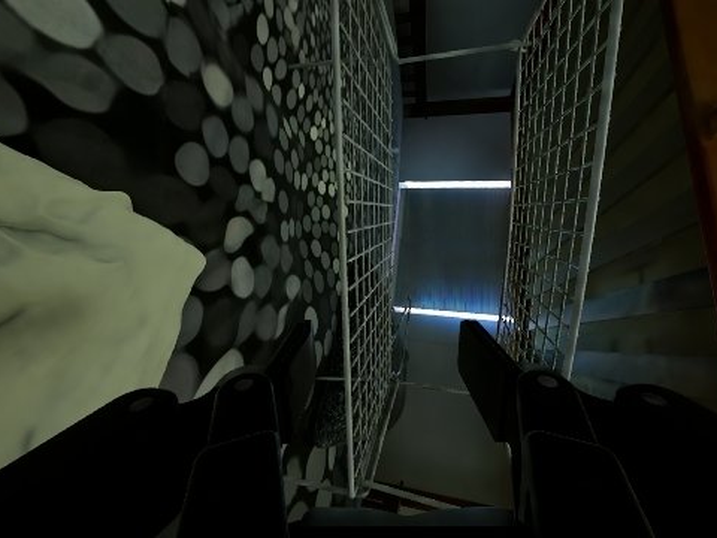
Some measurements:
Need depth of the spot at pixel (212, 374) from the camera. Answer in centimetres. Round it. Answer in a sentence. Its depth is about 31 centimeters.
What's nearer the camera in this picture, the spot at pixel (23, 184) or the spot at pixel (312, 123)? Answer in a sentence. The spot at pixel (23, 184) is the nearer one.
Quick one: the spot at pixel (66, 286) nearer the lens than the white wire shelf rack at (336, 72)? Yes
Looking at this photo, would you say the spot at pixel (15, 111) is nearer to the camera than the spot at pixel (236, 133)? Yes
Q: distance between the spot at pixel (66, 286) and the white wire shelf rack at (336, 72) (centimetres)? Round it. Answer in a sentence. The distance is about 23 centimeters.
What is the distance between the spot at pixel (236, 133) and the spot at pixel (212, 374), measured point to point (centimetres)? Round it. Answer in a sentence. It comes to 28 centimeters.
